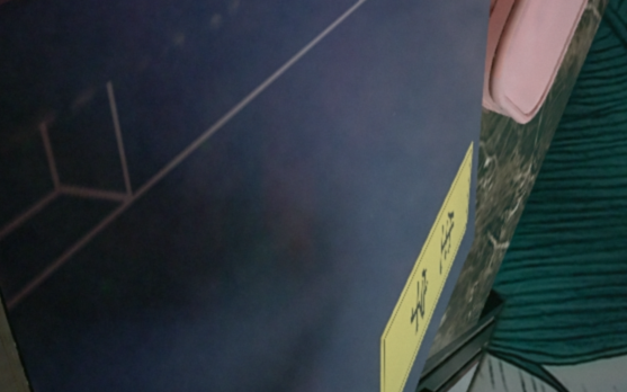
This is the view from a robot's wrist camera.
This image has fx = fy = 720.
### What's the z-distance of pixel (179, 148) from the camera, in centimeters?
6.1 cm

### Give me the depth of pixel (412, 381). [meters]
0.185 m

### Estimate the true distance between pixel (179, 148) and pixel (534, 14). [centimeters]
20.9 cm

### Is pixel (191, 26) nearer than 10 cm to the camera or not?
yes

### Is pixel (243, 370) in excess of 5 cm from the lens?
yes

